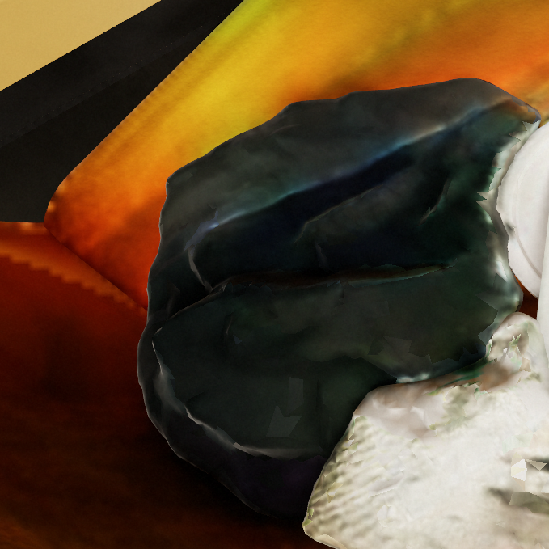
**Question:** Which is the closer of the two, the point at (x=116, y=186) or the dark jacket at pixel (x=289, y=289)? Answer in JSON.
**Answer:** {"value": "dark jacket at pixel (x=289, y=289)"}

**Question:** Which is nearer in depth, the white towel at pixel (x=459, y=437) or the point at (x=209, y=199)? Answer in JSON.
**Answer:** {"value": "white towel at pixel (x=459, y=437)"}

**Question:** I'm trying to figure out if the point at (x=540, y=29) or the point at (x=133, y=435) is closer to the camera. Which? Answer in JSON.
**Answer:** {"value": "point at (x=133, y=435)"}

